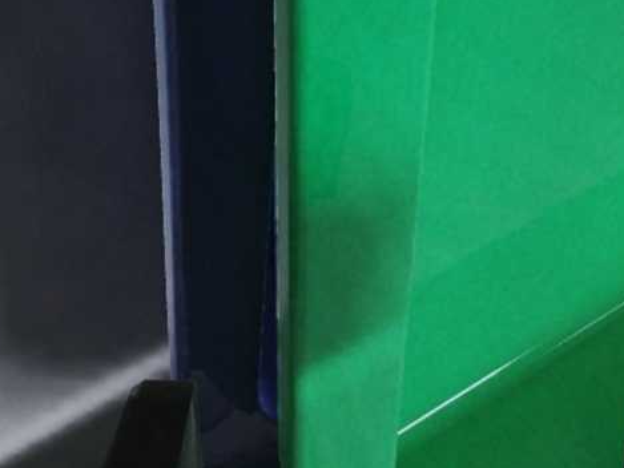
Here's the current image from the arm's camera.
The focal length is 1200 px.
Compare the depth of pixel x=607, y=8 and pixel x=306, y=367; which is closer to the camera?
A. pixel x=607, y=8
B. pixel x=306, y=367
B

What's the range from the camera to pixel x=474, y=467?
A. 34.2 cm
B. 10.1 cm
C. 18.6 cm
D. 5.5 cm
C

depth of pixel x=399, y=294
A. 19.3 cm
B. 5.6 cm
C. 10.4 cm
C

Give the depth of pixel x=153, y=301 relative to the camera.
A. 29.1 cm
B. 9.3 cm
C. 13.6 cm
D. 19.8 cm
D

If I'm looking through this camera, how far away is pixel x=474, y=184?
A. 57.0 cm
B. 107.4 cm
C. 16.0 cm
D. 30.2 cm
C

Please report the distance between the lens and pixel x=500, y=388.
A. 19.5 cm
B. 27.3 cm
A

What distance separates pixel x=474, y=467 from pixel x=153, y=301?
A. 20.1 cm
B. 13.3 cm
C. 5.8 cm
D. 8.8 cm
C

